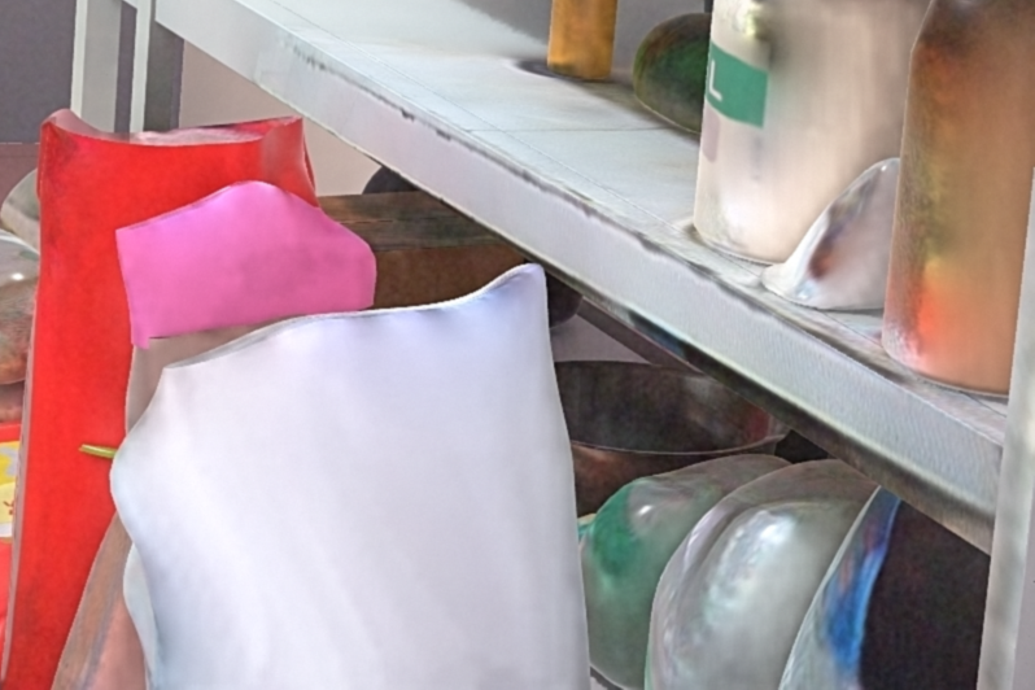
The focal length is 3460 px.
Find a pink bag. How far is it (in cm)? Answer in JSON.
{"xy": [241, 263], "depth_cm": 284.4}
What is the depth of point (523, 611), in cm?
262.0
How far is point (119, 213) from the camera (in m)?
3.068
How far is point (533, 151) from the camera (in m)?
3.089
